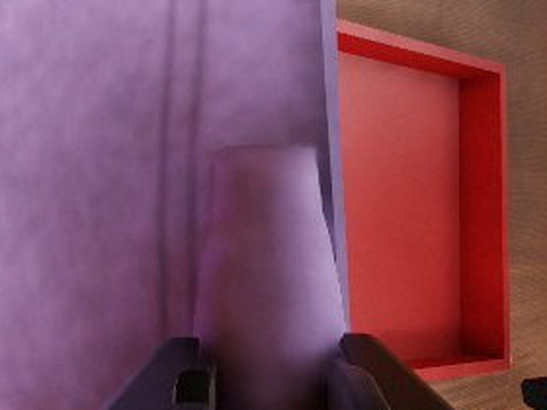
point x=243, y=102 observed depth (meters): 0.096
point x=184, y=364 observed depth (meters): 0.068
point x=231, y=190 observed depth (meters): 0.082
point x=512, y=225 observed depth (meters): 0.765
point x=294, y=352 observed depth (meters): 0.071
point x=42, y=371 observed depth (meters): 0.114
